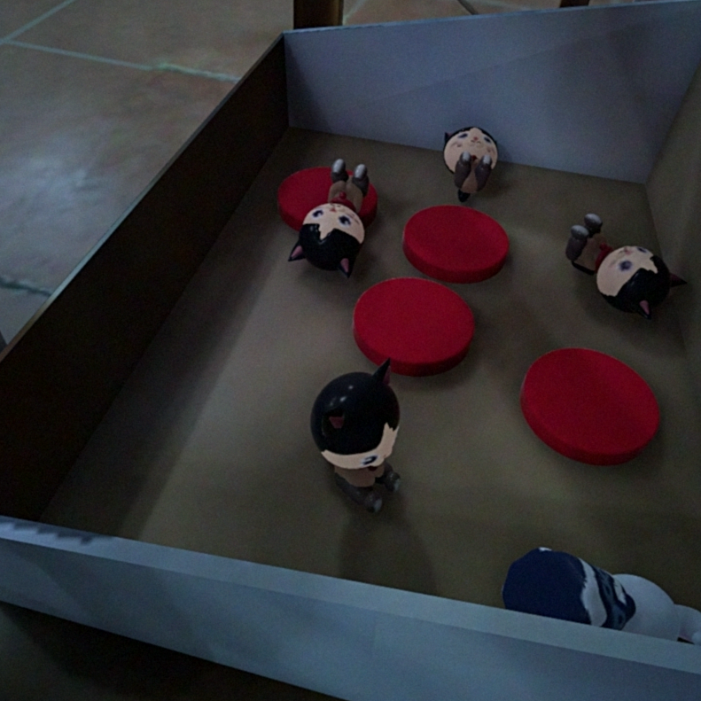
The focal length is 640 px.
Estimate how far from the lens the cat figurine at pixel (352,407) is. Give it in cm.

approximately 16.4 cm

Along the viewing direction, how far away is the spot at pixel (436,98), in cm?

approximately 30.7 cm

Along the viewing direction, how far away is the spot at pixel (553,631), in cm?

approximately 10.2 cm

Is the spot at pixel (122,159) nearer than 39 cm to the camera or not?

no

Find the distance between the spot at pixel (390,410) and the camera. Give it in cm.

approximately 16.9 cm

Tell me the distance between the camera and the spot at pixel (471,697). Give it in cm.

approximately 13.4 cm

